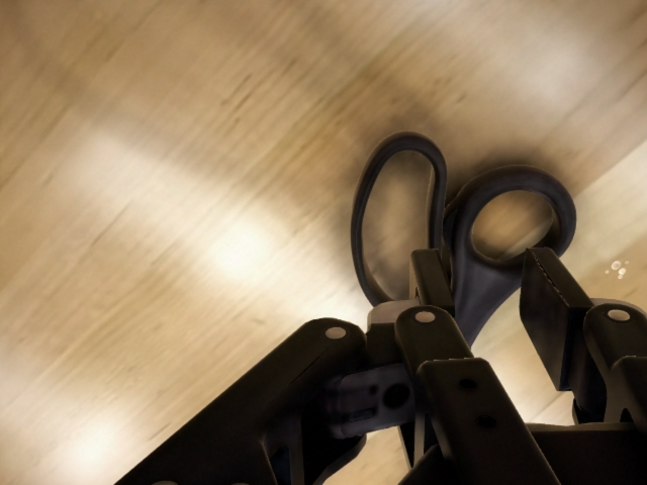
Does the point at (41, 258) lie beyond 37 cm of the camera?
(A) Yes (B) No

B

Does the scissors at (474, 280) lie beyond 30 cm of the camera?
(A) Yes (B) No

B

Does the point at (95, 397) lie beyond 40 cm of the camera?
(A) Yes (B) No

B

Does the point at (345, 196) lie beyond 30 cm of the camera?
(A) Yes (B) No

B

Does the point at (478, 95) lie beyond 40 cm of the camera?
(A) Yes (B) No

B

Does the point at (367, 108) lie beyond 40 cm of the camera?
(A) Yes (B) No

B

